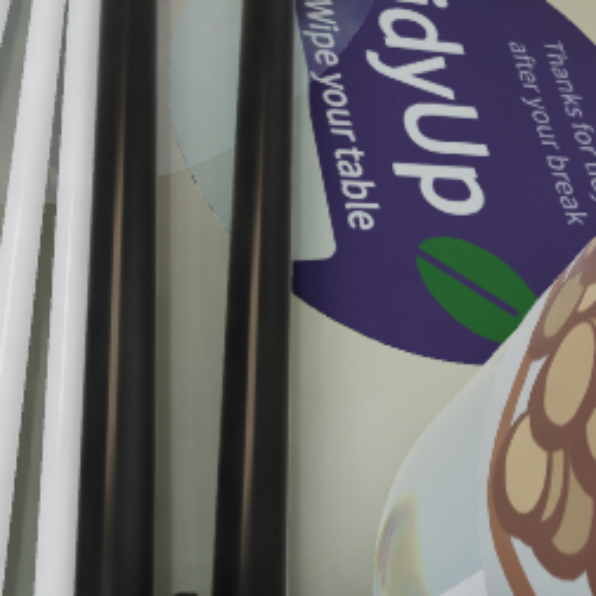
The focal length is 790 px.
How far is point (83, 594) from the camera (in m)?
0.107
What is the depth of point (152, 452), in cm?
11.8
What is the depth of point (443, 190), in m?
0.167
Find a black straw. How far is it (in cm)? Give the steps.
Position in the image: (266, 287)
Edge pixels: (222, 382), (290, 383)
Apparent span = √((290 - 222)² + (383 - 382)²) = 68 px
Actual span ≈ 1.1 cm
Depth = focal length × actual span / apparent span = 790 × 1.1 / 68 = 12.8 cm
